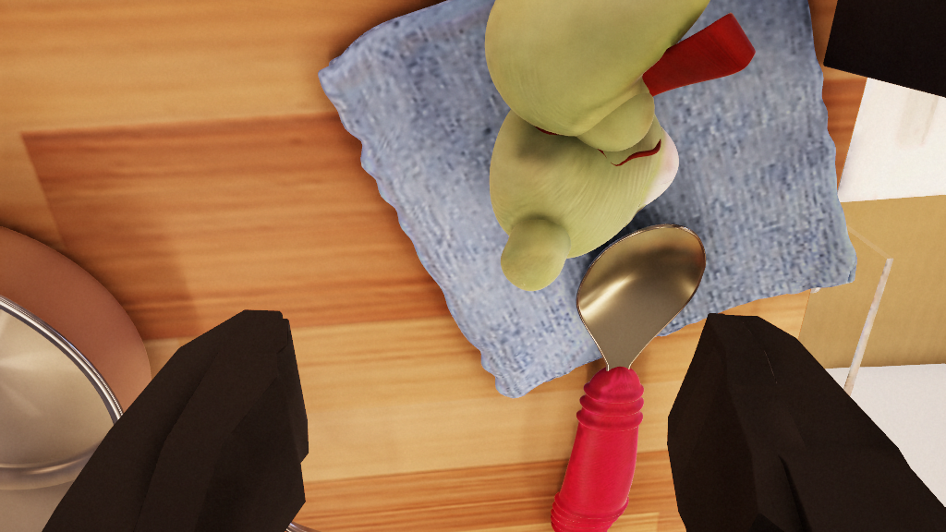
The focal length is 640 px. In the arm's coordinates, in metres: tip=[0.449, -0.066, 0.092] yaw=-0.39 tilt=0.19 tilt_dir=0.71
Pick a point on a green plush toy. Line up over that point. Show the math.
Green plush toy: at (599, 87)
Where the gripper would land: (460, 178)
Error right in the image ~ 0.018 m
Error up in the image ~ 0.032 m
Image right, in the arm's axes = (cos(yaw), sin(yaw)) = (cos(-0.39), sin(-0.39)) = (0.925, -0.380)
Image up, in the arm's axes = (-sin(yaw), cos(yaw)) = (0.380, 0.925)
Move = error right * image right + error up * image up = 0.018 * (0.925, -0.380) + 0.032 * (0.380, 0.925) = (0.029, 0.023) m
Target = tip + move = (0.449, -0.066) + (0.029, 0.023) = (0.478, -0.043) m
Distance to move = sqrt(0.029**2 + 0.023**2) = 0.037 m
Lined up to begin with (within 0.02 m)? 0.037 >= 0.02, so no
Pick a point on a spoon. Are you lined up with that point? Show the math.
Spoon: at (608, 432)
Where the gripper would land: (460, 178)
Error right in the image ~ 0.041 m
Error up in the image ~ -0.075 m
Image right, in the arm's axes = (cos(yaw), sin(yaw)) = (cos(-0.39), sin(-0.39)) = (0.925, -0.380)
Image up, in the arm's axes = (-sin(yaw), cos(yaw)) = (0.380, 0.925)
Move = error right * image right + error up * image up = 0.041 * (0.925, -0.380) + (-0.075) * (0.380, 0.925) = (0.009, -0.085) m
Target = tip + move = (0.449, -0.066) + (0.009, -0.085) = (0.458, -0.151) m
Distance to move = sqrt(0.009**2 + (-0.085)**2) = 0.085 m
Lined up (within 0.02 m)? 0.085 >= 0.02, so no
